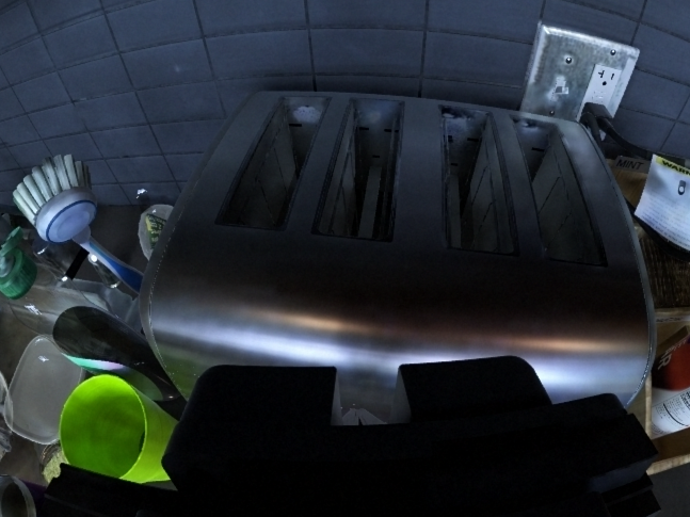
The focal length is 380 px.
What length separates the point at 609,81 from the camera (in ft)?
0.871

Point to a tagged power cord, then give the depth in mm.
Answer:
(688, 197), 210 mm

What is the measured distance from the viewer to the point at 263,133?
24.4 centimetres

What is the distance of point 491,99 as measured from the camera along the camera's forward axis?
0.319m

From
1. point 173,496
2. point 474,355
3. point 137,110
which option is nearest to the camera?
point 173,496

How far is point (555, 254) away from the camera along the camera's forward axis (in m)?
0.239

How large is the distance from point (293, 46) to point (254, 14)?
0.046 meters

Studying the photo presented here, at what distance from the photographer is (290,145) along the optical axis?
12.11 inches

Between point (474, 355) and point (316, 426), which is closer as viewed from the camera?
point (316, 426)

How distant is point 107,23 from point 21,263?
25.2cm

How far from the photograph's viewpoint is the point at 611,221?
0.185 metres

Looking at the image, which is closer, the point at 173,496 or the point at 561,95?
the point at 173,496

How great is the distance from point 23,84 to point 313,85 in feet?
1.213

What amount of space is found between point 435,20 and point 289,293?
251mm

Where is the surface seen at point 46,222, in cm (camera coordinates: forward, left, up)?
(18.3, 18.5, 2.1)

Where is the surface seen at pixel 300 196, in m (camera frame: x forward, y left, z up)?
(0.203, 0.024, 0.034)

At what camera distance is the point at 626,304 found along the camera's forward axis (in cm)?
15.8

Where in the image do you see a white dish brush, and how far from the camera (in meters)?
[69,211], 0.191 meters

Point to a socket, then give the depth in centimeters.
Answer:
(562,77), 27.7 centimeters

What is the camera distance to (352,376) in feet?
0.561
